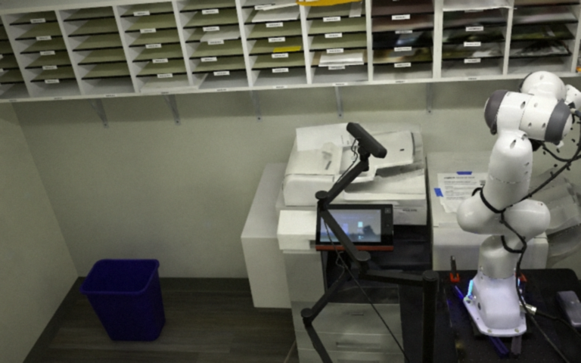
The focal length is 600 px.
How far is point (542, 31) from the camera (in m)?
2.286
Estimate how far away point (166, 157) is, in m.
3.098
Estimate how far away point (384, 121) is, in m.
2.819
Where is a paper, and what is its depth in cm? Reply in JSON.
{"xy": [309, 142], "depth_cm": 253.7}
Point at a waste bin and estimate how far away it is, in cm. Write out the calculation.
Pixel: (129, 302)
Edges: (121, 341), (123, 259)
Size in pixels = √((123 - 121)² + (341 - 259)²) = 82 px
True size ≈ 44.4 cm
Depth = focal length · true size / size in pixels = 600 · 44.4 / 82 = 324.9 cm
